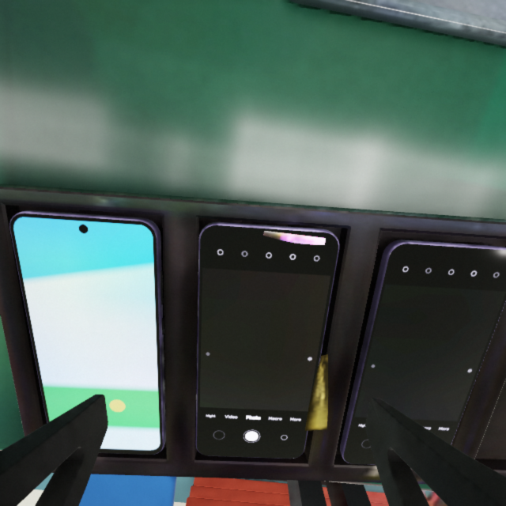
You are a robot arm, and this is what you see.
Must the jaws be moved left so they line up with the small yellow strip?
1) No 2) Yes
1)
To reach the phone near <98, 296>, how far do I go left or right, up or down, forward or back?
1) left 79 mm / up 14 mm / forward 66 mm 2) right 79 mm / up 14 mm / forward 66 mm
1)
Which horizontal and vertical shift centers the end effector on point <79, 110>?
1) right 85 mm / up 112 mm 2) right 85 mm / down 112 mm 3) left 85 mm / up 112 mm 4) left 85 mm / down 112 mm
3)
